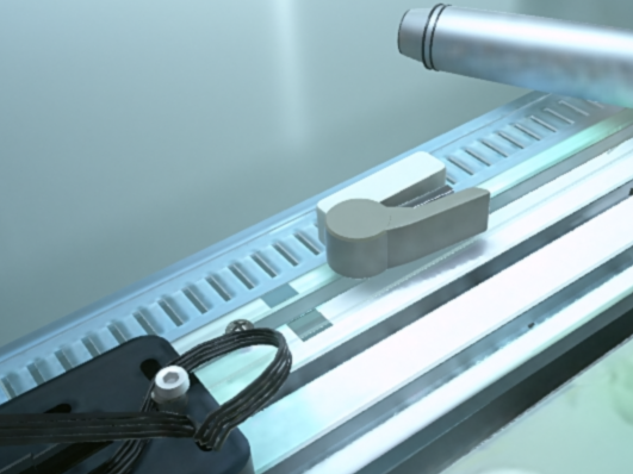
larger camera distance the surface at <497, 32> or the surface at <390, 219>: surface at <497, 32>
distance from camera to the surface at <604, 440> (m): 0.277
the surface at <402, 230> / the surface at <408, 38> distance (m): 0.157
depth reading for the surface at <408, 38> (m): 0.450
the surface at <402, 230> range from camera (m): 0.331
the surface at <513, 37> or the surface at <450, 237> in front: surface at <450, 237>
